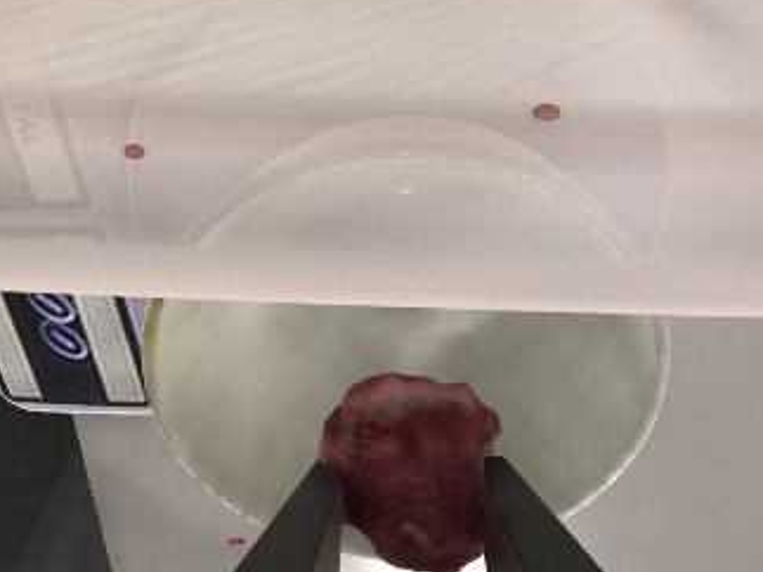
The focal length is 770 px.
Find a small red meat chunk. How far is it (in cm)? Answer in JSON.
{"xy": [407, 452], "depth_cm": 12.7}
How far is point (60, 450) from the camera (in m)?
0.483
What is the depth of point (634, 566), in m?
0.326
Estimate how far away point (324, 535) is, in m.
0.112
